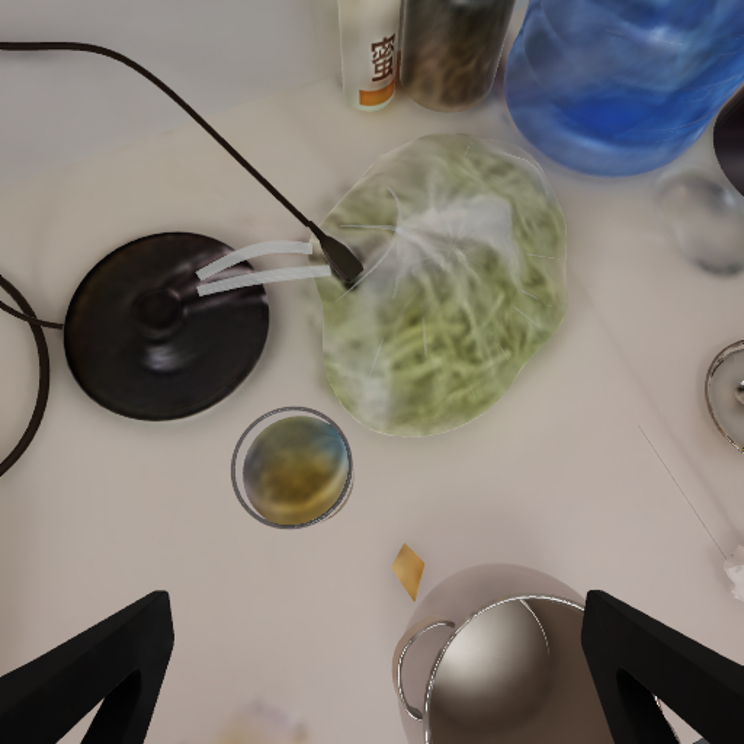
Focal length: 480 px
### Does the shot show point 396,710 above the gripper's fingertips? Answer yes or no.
No.

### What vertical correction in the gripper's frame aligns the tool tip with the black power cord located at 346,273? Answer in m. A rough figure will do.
Up: 0.05 m.

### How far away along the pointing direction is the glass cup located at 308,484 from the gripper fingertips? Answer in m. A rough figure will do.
0.18 m.

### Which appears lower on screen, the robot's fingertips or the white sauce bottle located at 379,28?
The robot's fingertips.

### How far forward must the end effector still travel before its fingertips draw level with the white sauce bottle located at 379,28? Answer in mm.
342 mm.

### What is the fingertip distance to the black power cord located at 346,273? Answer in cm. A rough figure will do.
27 cm.

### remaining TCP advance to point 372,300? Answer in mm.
249 mm.

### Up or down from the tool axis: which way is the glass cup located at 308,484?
Down.

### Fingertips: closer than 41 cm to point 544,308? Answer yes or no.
Yes.

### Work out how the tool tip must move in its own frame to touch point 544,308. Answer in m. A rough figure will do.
Right: 0.13 m, then up: 0.03 m, then forward: 0.28 m.

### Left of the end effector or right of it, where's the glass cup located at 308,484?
Left.

